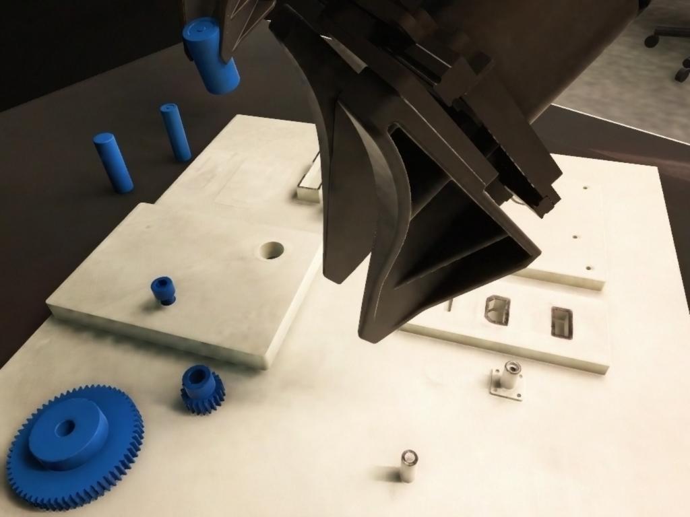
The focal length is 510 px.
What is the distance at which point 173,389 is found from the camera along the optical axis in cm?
28.5

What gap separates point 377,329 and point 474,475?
92mm

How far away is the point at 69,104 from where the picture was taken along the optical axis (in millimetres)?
557

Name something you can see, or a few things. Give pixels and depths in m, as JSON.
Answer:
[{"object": "small blue toothed cylinder", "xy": [201, 398], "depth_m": 0.267}, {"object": "blue disc", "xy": [69, 431], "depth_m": 0.256}, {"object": "tiny blue fastener", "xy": [160, 286], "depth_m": 0.310}, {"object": "slender blue cylinder", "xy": [172, 115], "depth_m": 0.432}, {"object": "large blue cylinder", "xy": [227, 77], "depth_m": 0.469}]

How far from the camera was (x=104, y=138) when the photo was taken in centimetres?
40.2

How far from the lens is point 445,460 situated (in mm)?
251

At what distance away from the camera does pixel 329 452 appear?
0.838ft

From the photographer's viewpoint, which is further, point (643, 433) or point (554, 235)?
point (554, 235)

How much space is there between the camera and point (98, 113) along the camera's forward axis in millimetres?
540

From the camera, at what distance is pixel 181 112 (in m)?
0.534

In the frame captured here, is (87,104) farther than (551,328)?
Yes

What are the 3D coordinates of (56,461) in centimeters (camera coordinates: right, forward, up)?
(-13.3, 23.6, -9.4)

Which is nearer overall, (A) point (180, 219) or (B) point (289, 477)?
(B) point (289, 477)

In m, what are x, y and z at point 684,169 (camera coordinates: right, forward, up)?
(0.285, 0.429, 0.074)

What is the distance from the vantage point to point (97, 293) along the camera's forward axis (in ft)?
1.054

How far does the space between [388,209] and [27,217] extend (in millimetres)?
369

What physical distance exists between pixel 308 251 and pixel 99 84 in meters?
0.410

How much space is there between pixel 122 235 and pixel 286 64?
0.344 m
